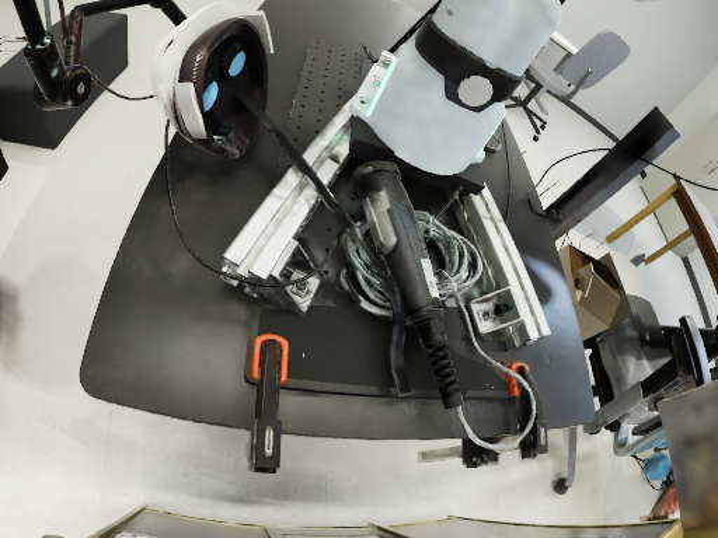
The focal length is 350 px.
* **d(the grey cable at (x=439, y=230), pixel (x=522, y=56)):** 20.8 cm.
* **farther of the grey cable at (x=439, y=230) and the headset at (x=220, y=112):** The grey cable.
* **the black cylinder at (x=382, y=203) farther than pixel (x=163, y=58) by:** 11.1 cm.
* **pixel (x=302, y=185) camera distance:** 34.1 cm.
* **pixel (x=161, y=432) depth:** 76.3 cm.
